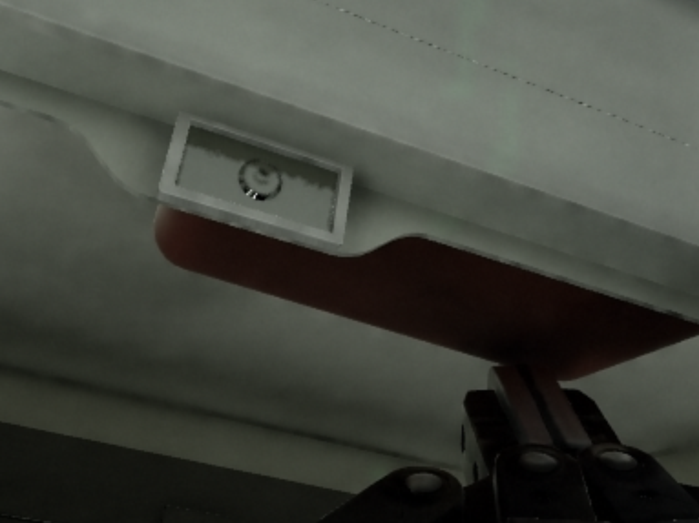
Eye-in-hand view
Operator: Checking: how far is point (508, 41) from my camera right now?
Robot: Roughly 11.3 cm.
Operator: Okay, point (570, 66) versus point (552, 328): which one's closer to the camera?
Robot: The nearer one is point (570, 66).
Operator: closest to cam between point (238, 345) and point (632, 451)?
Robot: Point (632, 451) is closer.
